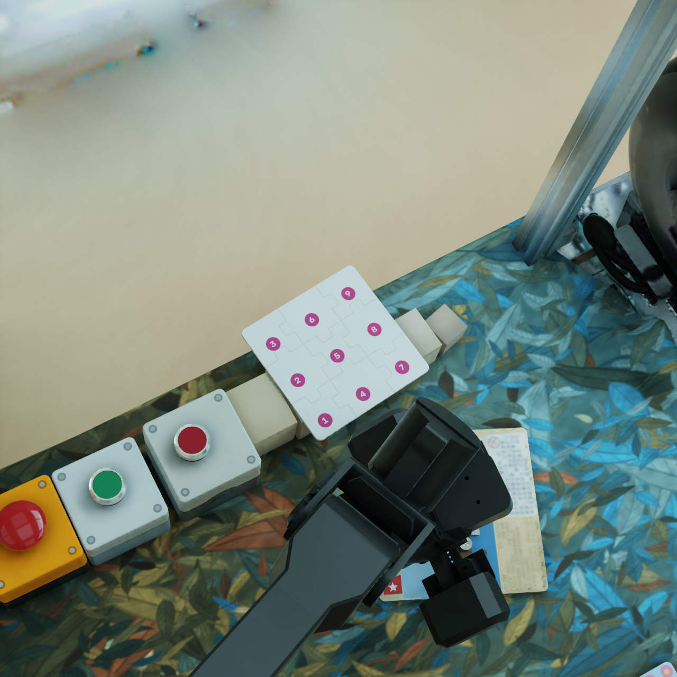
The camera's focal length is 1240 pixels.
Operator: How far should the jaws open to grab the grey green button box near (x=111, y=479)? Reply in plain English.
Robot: Just about 0.072 meters.
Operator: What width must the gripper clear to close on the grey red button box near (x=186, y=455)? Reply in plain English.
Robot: Probably around 0.085 meters.
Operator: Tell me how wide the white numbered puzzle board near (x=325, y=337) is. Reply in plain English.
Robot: 0.119 meters wide.
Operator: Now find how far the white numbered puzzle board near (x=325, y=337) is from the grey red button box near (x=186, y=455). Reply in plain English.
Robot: approx 0.166 meters
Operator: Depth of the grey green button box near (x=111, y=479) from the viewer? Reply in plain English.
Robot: The grey green button box near (x=111, y=479) sits about 0.987 meters away.
